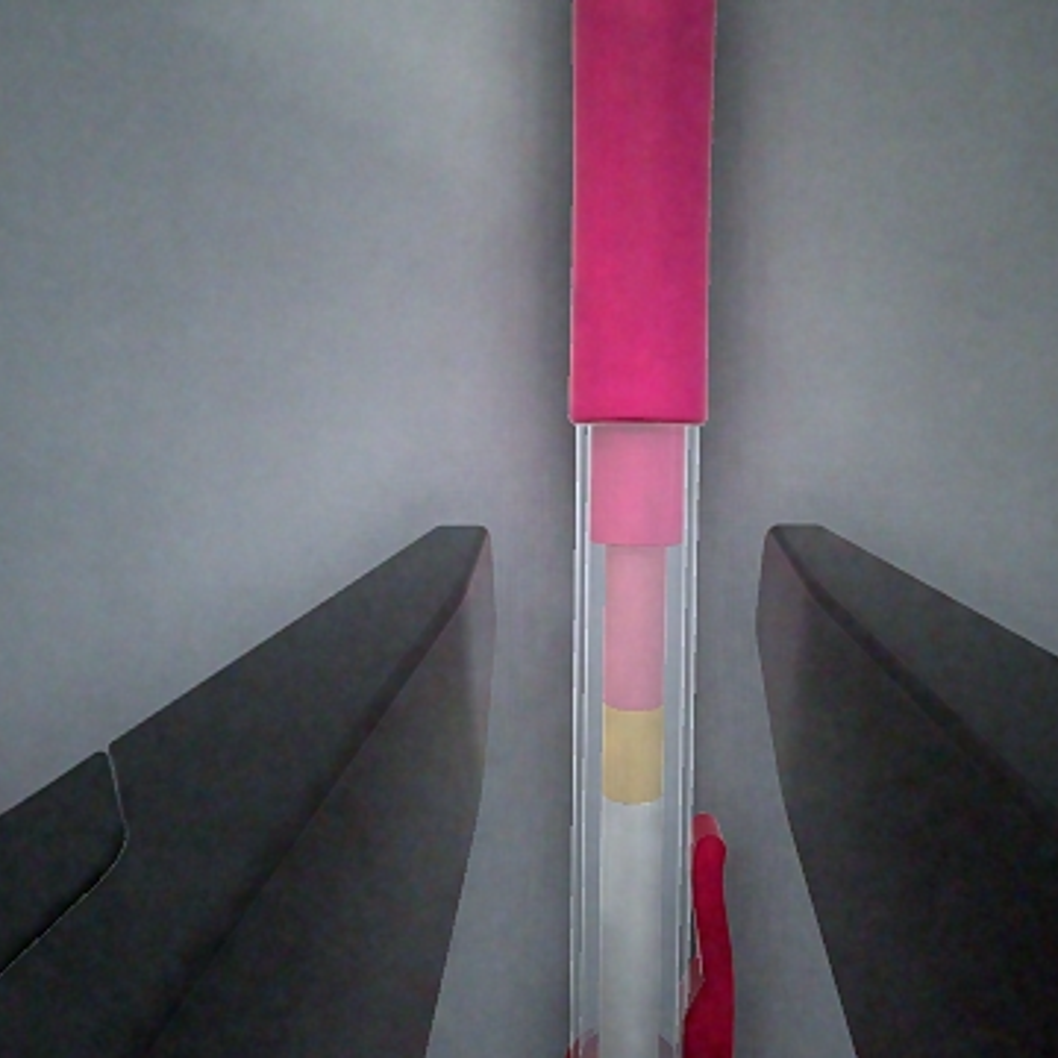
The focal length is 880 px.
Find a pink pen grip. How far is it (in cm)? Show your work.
Pixel: (648, 60)
Endpoints: (573, 212), (710, 213)
Apparent span = √((710 - 573)² + (213 - 212)²) = 137 px
Real span ≈ 1.1 cm
Depth = focal length × real span / apparent span = 880 × 1.1 / 137 = 7.1 cm
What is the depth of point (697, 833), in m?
0.076
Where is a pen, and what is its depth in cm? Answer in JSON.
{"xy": [612, 1009], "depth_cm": 7.3}
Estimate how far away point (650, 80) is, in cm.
6.7
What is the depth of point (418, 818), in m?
0.048
